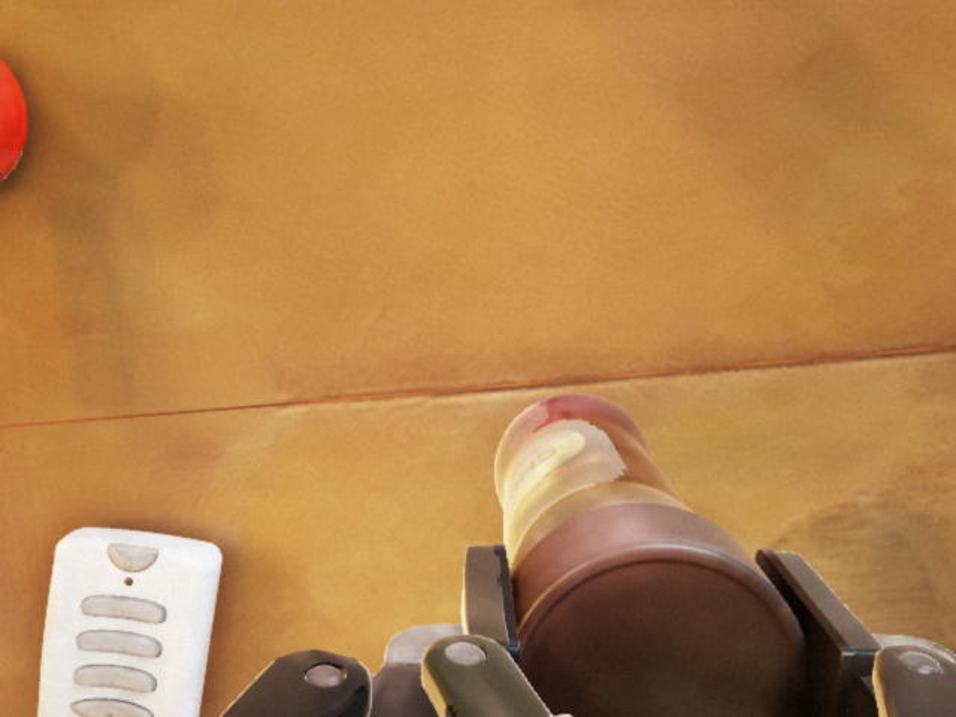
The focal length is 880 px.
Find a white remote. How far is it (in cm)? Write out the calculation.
Location: (103, 620)
Endpoints: (46, 618), (210, 639)
Size in pixels = √((210 − 46)² + (639 − 618)²) = 165 px
Actual size ≈ 5.0 cm
Distance from the camera = focal length × actual size / size in pixels = 880 × 5.0 / 165 = 26.7 cm
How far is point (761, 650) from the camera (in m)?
0.137
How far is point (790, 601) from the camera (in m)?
0.146
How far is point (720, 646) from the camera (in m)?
0.137
